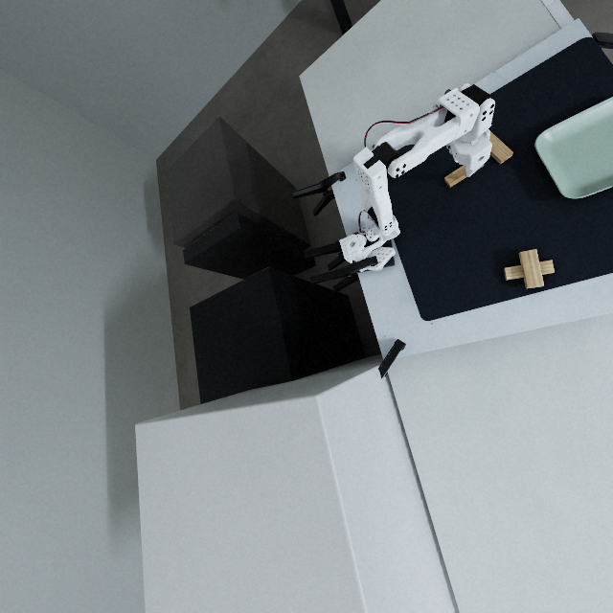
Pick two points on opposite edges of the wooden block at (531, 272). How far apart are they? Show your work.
Physical span ≈ 6.4 cm
Endpoints: (527, 251), (535, 287)
Span in the image = sqrt((535 - 527)^2 + (287 - 251)^2) = 37 px
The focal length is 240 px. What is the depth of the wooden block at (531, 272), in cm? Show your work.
Distance from the camera = focal length * physical span / span in the image = 240 * 6.4 / 37 = 41.5 cm
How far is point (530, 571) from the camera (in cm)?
39.7
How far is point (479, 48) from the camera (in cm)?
50.3
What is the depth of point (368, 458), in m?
0.344
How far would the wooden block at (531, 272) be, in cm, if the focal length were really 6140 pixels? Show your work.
Distance from the camera = focal length * physical span / span in the image = 6140 * 6.4 / 37 = 1062.1 cm
